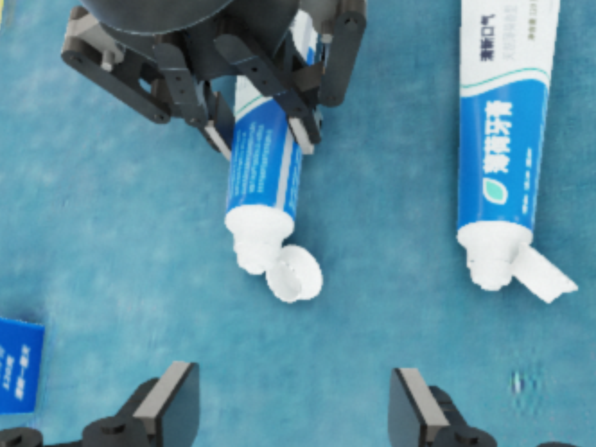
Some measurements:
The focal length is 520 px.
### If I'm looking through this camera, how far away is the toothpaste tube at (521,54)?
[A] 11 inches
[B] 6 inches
[A]

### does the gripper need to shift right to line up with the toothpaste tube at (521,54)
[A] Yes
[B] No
[A]

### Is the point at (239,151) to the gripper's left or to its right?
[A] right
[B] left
[B]

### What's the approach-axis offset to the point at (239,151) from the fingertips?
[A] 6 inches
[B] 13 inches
[A]

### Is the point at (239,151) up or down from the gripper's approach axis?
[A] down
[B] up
[B]

